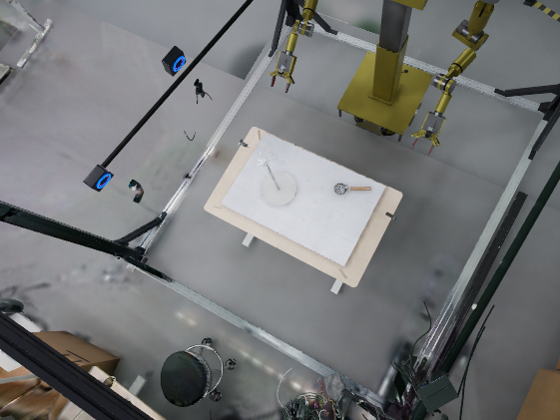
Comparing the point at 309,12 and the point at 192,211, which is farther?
the point at 192,211

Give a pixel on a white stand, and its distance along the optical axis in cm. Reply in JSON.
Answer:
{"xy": [279, 196], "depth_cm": 233.6}

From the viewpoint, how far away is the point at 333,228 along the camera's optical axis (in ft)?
7.347

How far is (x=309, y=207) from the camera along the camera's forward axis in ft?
7.534

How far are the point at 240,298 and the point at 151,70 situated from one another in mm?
2090

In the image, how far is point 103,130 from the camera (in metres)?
3.424

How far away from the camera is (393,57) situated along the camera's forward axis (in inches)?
91.24

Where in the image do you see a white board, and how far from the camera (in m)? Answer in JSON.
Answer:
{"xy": [334, 215], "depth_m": 2.258}

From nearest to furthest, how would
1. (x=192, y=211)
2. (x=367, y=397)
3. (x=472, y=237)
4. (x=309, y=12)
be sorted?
(x=309, y=12) < (x=367, y=397) < (x=472, y=237) < (x=192, y=211)

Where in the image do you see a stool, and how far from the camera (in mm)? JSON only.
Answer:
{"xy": [189, 390], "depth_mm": 2311}

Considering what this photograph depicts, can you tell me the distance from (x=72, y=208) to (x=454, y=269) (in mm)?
2889

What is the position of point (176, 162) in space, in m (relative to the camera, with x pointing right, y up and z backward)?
(-0.813, 0.376, -3.231)

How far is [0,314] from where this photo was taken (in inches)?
32.84

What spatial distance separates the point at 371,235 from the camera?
221.4cm

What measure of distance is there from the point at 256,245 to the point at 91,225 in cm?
131.7

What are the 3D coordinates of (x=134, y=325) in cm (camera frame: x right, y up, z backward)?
(-103.3, -82.2, -292.6)

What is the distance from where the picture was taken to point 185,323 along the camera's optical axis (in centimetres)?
286.9

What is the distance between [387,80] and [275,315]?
5.618 ft

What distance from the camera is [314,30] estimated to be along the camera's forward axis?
131.21 inches

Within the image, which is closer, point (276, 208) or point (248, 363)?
point (276, 208)
